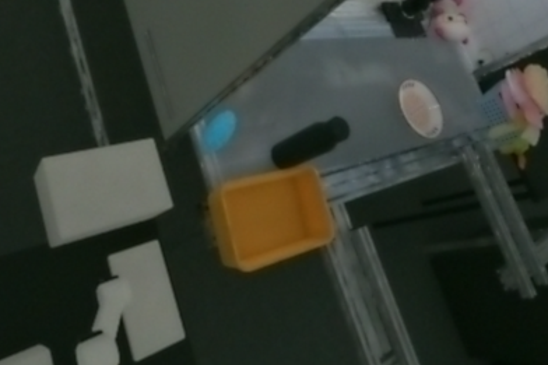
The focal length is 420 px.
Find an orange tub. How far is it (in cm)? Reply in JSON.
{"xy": [255, 238], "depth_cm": 86.5}
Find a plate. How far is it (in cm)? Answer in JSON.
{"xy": [422, 119], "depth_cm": 128.3}
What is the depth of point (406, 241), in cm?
219.4
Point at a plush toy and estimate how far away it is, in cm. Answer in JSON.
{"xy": [449, 25], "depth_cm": 145.6}
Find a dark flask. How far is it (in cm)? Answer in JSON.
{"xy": [330, 132], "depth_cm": 80.0}
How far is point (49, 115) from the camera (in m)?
1.504
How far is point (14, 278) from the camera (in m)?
0.634
